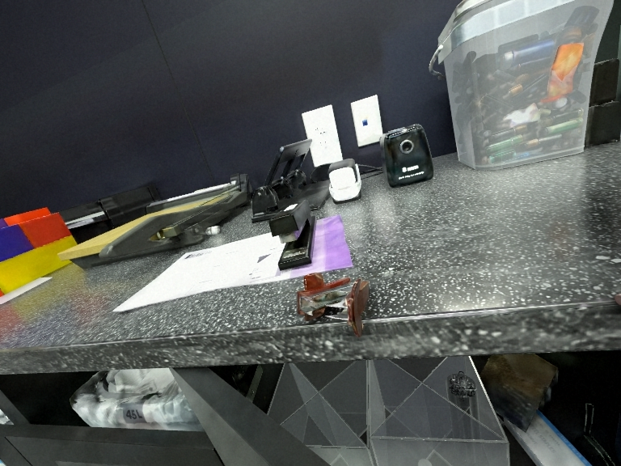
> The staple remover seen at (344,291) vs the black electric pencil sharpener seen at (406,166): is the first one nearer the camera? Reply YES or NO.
YES
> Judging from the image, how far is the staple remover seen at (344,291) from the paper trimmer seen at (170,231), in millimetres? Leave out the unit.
393
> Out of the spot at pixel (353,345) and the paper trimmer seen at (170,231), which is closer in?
spot at pixel (353,345)
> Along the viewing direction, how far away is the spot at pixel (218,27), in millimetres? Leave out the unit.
681
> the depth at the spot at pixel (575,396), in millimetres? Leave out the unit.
441
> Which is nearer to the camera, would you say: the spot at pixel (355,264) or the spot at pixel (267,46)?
spot at pixel (355,264)
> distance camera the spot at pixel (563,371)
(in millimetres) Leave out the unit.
482
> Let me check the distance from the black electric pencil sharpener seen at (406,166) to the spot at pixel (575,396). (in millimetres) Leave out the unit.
480
